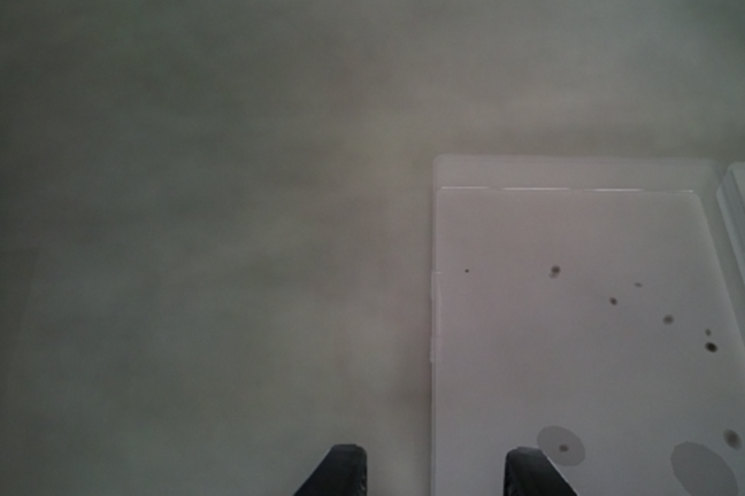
side shift to align with the spot at pixel <263, 490>	left: 1.7in
forward distance from the jaw tips along the gripper's pointing direction to the spot at pixel <263, 490>	1.4in
distance from fingertips to the spot at pixel <529, 84>	6.7in
tool-frame up/down offset to the spot at pixel <263, 490>	down: 1.0in
